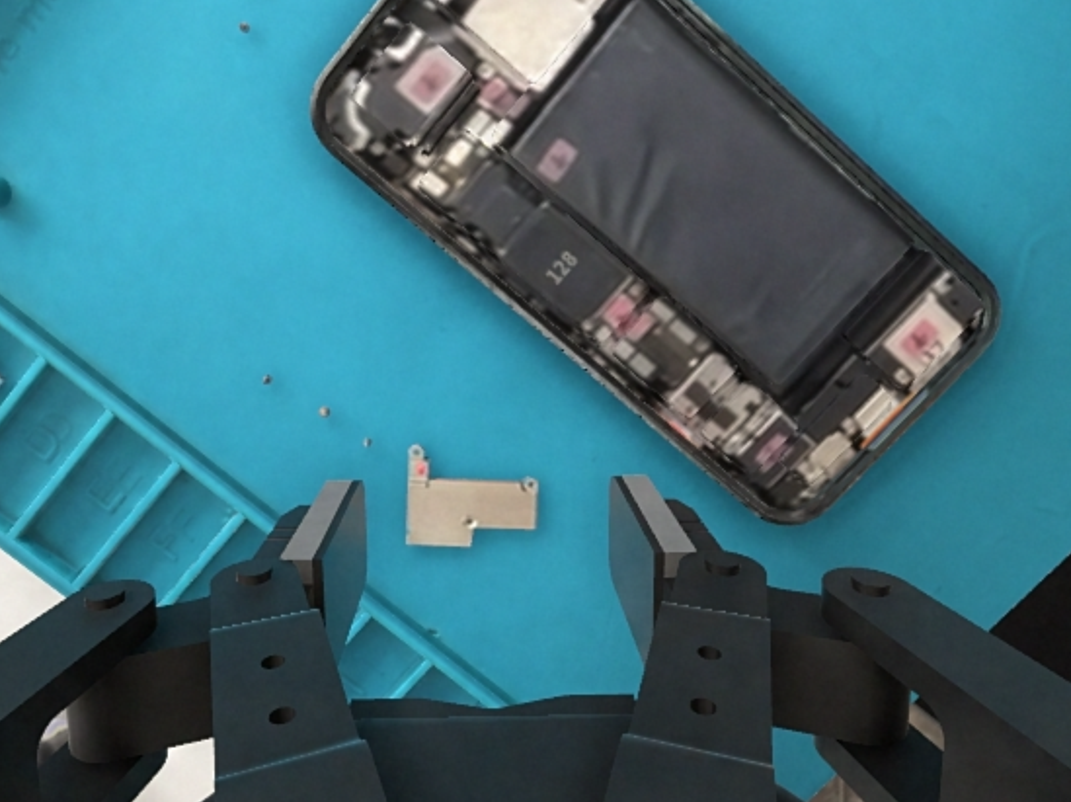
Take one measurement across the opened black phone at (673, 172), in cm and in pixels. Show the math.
Actual span ≈ 7.3 cm
Edges: (532, 325), (768, 72)
Span in the image = √((768 − 532)² + (325 − 72)²) = 346 px
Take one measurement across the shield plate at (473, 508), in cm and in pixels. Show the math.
Actual span ≈ 3.1 cm
Edges: (407, 494), (538, 498)
Span in the image = √((538 − 407)² + (498 − 494)²) = 131 px
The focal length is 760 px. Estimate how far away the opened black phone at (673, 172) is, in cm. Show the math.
Distance = focal length × actual span / span in the image = 760 × 7.3 / 346 = 16.0 cm
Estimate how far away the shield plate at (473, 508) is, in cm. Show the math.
Distance = focal length × actual span / span in the image = 760 × 3.1 / 131 = 18.0 cm
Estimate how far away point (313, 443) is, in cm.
18.0
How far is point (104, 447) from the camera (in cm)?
18.0
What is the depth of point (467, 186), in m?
0.163
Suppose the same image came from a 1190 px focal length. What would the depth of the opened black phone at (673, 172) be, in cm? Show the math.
Distance = focal length × actual span / span in the image = 1190 × 7.3 / 346 = 25.1 cm
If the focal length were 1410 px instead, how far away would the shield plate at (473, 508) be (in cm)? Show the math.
Distance = focal length × actual span / span in the image = 1410 × 3.1 / 131 = 33.4 cm
